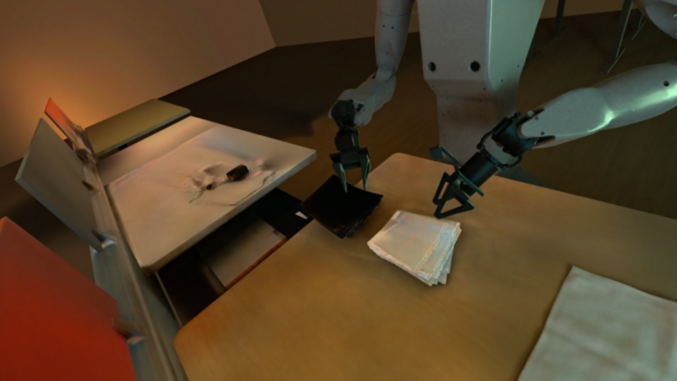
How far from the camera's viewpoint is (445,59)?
75.2cm

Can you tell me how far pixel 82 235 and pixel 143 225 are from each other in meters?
0.236

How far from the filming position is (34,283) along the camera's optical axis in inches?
19.15

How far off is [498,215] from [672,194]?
149.9 centimetres

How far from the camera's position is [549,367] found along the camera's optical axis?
1.491ft

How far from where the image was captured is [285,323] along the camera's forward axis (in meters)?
0.645

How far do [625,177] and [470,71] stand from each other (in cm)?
159.3

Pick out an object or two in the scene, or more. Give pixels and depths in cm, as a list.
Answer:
- folded black towel (348,208): 75.9 cm
- folded white towel (419,253): 61.9 cm

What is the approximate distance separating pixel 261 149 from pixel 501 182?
1.049 meters

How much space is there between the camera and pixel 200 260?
1074mm

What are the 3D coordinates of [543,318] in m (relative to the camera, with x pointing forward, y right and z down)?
(0.517, 0.369, 0.231)

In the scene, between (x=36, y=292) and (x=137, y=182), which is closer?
(x=36, y=292)

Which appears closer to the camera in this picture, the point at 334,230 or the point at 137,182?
the point at 334,230

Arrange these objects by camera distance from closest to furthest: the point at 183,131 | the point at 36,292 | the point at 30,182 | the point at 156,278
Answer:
the point at 36,292 → the point at 30,182 → the point at 156,278 → the point at 183,131

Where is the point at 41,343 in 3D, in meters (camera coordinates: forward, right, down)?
(0.403, -0.417, 0.215)

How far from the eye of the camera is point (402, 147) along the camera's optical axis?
2511 mm

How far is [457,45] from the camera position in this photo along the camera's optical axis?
711mm

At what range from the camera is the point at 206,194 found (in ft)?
3.934
